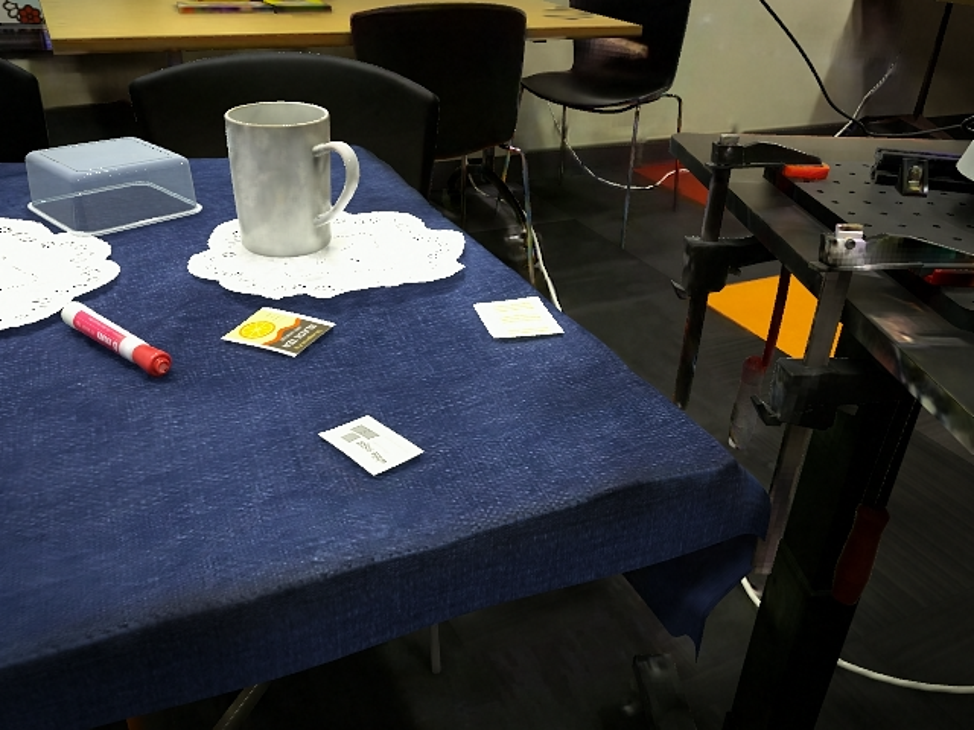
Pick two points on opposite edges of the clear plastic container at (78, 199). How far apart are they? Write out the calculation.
True span ~ 15.8 cm
Edges: (32, 198), (191, 174)
Apparent span = sqrt((191 - 32)**2 + (198 - 174)**2) = 161 px
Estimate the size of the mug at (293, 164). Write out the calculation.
True span ~ 14.6 cm
Edges: (286, 102), (305, 255)
Apparent span = sqrt((305 - 286)**2 + (255 - 102)**2) = 154 px
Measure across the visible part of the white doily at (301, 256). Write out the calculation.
True span ~ 25.0 cm
Edges: (188, 265), (464, 245)
Apparent span = sqrt((464 - 188)**2 + (265 - 245)**2) = 277 px
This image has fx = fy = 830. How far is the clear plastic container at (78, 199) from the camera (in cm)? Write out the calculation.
Distance = focal length * true span / apparent span = 830 * 15.8 / 161 = 81.5 cm
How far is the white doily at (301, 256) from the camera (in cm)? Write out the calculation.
Distance = focal length * true span / apparent span = 830 * 25.0 / 277 = 74.9 cm
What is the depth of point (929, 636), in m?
1.391
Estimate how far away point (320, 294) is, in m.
0.671
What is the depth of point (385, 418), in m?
0.545
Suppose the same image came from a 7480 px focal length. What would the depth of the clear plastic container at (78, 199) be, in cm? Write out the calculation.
Distance = focal length * true span / apparent span = 7480 * 15.8 / 161 = 734.1 cm
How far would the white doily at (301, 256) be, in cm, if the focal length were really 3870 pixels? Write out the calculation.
Distance = focal length * true span / apparent span = 3870 * 25.0 / 277 = 349.3 cm
